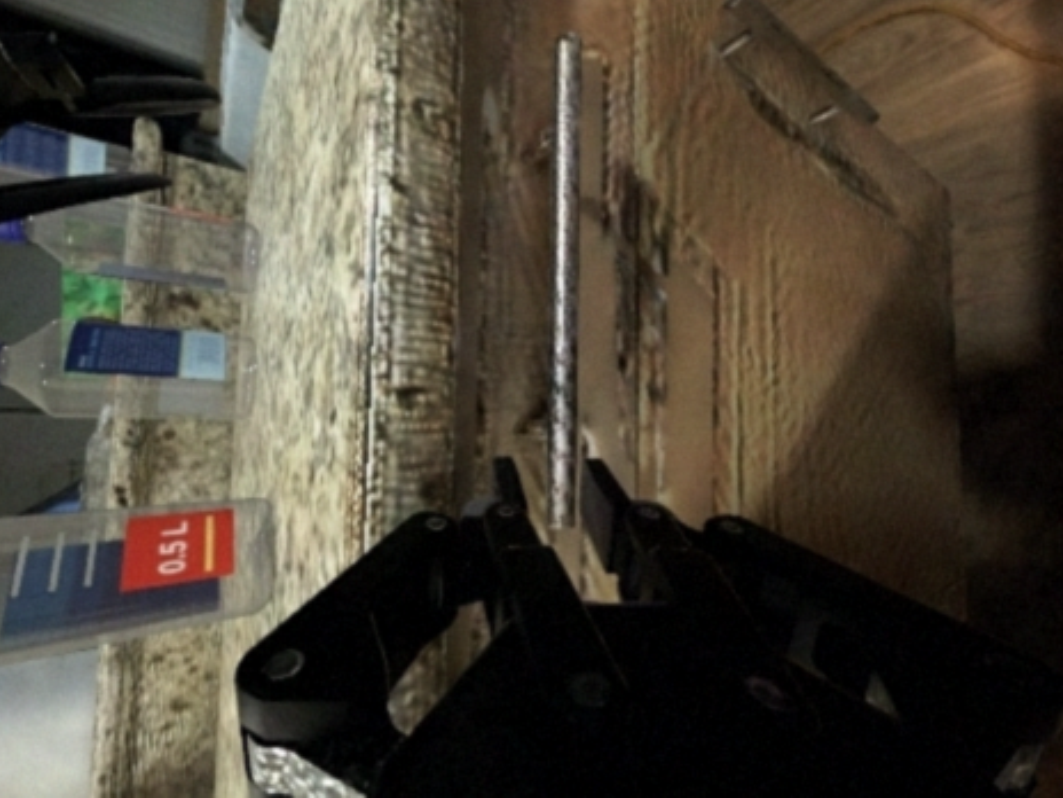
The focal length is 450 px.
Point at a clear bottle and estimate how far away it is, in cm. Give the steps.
Location: (76, 574)
Opposite edges: (40, 514), (68, 653)
Size in pixels = √((68 - 40)² + (653 - 514)²) = 142 px
Actual size ≈ 6.5 cm
Depth = focal length × actual size / size in pixels = 450 × 6.5 / 142 = 20.6 cm
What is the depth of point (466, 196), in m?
0.196
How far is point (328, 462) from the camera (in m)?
0.163
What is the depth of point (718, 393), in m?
0.288
